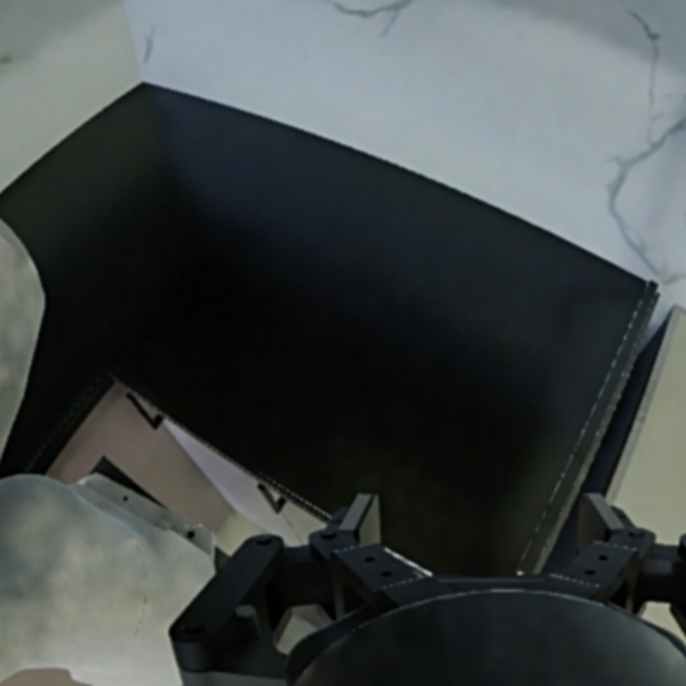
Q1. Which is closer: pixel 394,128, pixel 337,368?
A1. Pixel 337,368.

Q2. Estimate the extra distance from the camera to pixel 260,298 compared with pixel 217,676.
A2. Around 67.8 centimetres.

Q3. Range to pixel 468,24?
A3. Around 65.1 centimetres.

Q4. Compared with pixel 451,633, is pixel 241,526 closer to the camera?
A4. No.

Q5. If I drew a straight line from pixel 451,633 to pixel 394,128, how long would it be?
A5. Around 90.1 centimetres.

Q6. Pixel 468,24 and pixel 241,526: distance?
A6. Around 128.8 centimetres.

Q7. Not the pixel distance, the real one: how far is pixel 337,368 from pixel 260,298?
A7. Around 16.3 centimetres.

